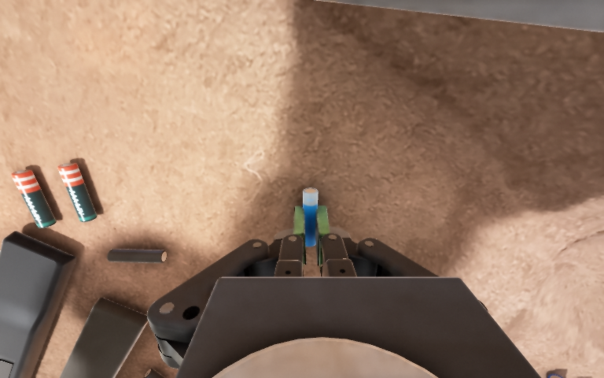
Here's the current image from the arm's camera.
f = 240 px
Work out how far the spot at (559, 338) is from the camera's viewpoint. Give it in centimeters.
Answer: 21 cm
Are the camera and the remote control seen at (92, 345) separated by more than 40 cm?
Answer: no
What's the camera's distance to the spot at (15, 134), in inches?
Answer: 7 in
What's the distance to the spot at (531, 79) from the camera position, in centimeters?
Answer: 13 cm
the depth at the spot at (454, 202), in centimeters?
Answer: 19 cm
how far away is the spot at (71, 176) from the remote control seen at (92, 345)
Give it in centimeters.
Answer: 17 cm
